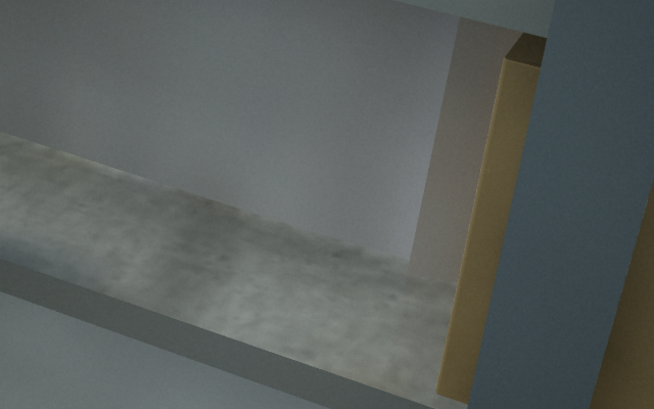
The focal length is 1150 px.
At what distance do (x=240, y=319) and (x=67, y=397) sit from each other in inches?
18.71

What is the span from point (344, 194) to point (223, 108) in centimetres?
16.2

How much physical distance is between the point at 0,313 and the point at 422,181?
61.1cm

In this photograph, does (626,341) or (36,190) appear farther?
(36,190)

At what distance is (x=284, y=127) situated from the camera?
1.227 meters

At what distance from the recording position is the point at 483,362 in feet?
3.212

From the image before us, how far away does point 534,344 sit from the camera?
37.47 inches

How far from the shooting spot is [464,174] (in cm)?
115.5

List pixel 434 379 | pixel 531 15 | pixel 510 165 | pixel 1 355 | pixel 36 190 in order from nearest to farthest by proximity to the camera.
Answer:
pixel 531 15 → pixel 510 165 → pixel 434 379 → pixel 36 190 → pixel 1 355

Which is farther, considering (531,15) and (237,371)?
(237,371)

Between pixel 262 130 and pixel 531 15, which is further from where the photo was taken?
pixel 262 130

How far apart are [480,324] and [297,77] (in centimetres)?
35.4

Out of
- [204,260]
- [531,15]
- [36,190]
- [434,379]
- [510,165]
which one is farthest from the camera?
[36,190]

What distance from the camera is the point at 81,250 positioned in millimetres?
1180

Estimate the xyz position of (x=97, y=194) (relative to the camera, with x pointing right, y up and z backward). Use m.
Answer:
(-0.254, 0.011, -1.277)

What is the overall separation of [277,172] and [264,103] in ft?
0.252

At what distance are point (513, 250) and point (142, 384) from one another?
2.177 feet

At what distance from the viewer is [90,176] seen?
1310 millimetres

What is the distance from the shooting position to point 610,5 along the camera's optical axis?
2.644 ft

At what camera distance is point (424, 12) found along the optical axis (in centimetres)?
113.0

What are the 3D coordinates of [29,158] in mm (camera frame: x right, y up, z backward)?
(-343, 52, -1328)

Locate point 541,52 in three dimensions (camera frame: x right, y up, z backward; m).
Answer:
(0.166, 0.118, -0.896)

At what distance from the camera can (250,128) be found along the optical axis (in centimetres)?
124.3
